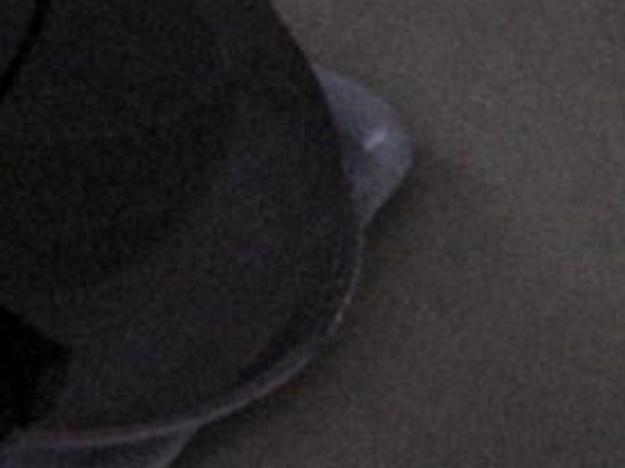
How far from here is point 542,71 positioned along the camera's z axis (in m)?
1.19

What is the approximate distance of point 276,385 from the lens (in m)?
1.03

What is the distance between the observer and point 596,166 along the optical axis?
1.15 metres

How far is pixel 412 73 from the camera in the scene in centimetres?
117.3

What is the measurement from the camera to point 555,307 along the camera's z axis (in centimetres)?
109.7

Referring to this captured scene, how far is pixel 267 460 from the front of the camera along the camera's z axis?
1.03 metres

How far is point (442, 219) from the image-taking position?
3.674 ft

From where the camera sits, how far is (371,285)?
3.579 ft

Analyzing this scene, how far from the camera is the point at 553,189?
1.14m
